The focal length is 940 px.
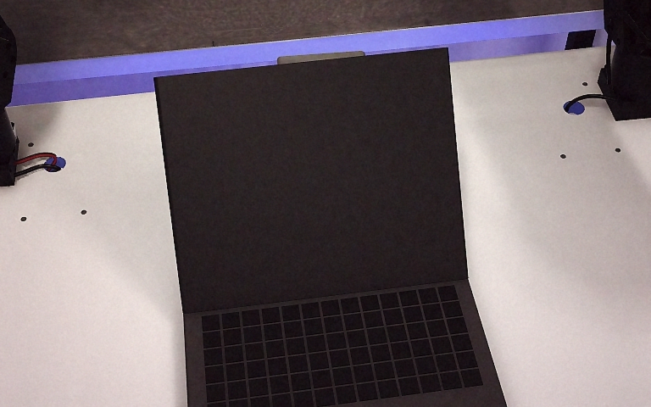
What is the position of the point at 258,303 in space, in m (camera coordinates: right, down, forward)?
(-0.050, 0.076, 0.712)

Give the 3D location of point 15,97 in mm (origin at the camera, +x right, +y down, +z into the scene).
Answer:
(-641, -218, 1954)

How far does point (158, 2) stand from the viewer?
3.241 ft

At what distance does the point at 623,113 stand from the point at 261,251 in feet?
1.214

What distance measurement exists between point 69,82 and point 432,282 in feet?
4.582

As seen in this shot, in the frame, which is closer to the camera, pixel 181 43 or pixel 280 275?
pixel 280 275

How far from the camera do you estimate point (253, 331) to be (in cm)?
69.6

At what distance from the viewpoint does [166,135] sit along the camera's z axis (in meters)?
0.692

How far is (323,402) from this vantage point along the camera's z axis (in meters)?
0.655

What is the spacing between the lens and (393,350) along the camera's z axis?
683 mm

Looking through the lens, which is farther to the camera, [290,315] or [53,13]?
[53,13]

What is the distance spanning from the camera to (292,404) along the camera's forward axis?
656 millimetres

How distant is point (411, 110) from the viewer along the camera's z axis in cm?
70.8

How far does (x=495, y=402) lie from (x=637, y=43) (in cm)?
34.2

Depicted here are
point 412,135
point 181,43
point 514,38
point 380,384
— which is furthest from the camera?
point 514,38

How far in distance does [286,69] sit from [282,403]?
24.0cm

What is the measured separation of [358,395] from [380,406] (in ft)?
0.057

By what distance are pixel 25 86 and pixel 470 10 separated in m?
1.230

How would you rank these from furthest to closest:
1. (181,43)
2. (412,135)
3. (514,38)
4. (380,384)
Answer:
(514,38) → (181,43) → (412,135) → (380,384)

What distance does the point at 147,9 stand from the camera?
0.981m

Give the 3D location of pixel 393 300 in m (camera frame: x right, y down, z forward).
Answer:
(0.052, 0.073, 0.713)

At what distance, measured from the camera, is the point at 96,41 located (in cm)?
94.8
